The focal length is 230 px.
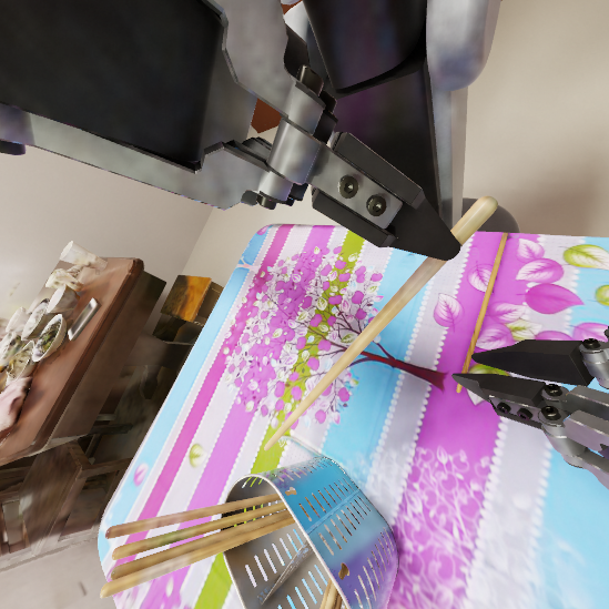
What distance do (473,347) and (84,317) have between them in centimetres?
122.0

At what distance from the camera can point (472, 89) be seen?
1.33 m

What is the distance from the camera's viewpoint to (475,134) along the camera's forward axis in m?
1.20

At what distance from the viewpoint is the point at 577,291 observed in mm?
246

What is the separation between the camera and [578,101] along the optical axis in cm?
99.0

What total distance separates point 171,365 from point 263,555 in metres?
1.39

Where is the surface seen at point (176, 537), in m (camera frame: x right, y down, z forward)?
(-0.102, 0.191, 0.184)

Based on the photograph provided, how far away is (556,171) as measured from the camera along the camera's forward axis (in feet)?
3.04

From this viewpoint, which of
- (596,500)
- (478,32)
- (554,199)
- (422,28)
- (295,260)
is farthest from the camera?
(554,199)

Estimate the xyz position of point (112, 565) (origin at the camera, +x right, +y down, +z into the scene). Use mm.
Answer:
(-350, 485, 424)

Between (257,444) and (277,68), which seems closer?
(277,68)

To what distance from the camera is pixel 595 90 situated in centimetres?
97.2

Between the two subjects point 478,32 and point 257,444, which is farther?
point 257,444

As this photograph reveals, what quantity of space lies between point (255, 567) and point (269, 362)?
26.7 cm

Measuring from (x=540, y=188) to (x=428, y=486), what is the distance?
1321 mm

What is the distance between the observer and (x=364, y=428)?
30.1 cm

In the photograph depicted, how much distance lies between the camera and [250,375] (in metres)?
0.44
